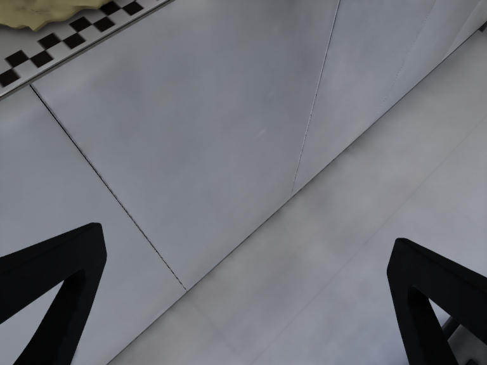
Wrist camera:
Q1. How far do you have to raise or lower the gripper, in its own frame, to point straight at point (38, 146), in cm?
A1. down 4.9 cm

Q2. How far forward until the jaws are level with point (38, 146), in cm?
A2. 19.0 cm

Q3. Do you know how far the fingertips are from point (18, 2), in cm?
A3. 29.3 cm

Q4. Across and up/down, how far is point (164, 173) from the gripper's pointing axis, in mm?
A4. left 117 mm; down 150 mm

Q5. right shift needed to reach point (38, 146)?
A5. no

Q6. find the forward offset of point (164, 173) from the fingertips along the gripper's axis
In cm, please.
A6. 33.6 cm

